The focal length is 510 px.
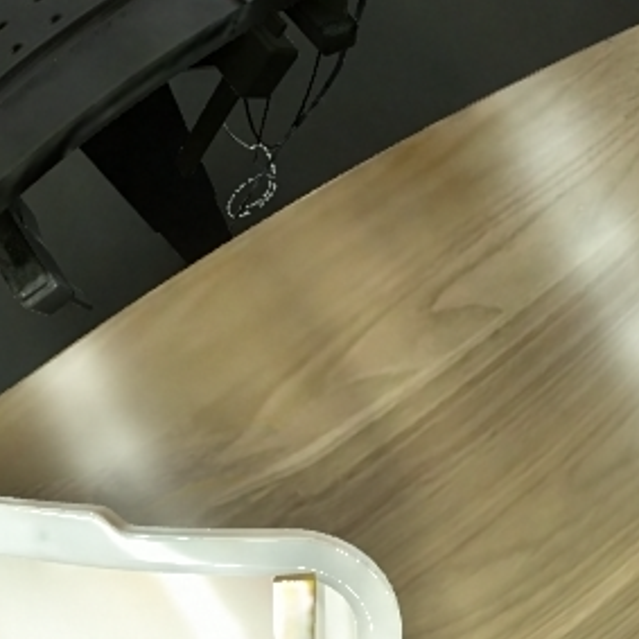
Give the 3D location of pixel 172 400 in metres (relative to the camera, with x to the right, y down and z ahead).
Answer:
(-0.072, 0.040, 0.242)

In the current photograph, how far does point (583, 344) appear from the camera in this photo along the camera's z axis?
25.4 cm

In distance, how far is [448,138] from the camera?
26.9 centimetres

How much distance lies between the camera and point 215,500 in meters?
0.235

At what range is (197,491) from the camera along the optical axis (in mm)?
235

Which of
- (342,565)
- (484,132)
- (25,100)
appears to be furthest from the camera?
(484,132)

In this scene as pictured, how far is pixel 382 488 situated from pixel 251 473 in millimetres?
64

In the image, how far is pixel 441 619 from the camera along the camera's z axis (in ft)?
0.751

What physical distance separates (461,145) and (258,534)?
0.743 ft

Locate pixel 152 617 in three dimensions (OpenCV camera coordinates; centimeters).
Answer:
(-8.4, 15.3, 22.1)

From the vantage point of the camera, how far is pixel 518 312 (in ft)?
0.837

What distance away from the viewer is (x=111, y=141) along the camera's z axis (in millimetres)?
373

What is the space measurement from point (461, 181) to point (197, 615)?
26.6cm

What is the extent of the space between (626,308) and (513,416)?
0.096 meters

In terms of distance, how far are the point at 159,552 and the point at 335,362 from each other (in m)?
0.131

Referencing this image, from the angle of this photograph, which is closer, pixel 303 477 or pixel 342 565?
pixel 342 565

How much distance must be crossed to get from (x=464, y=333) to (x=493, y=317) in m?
0.019

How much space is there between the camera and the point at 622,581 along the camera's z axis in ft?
0.767

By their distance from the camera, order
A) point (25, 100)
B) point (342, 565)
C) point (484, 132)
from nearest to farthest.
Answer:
point (342, 565) < point (25, 100) < point (484, 132)

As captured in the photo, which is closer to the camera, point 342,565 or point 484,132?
point 342,565

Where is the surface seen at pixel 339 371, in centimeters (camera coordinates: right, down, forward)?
(1.0, 2.5, 24.7)

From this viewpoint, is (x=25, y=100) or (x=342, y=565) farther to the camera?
(x=25, y=100)

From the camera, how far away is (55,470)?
23.3 cm
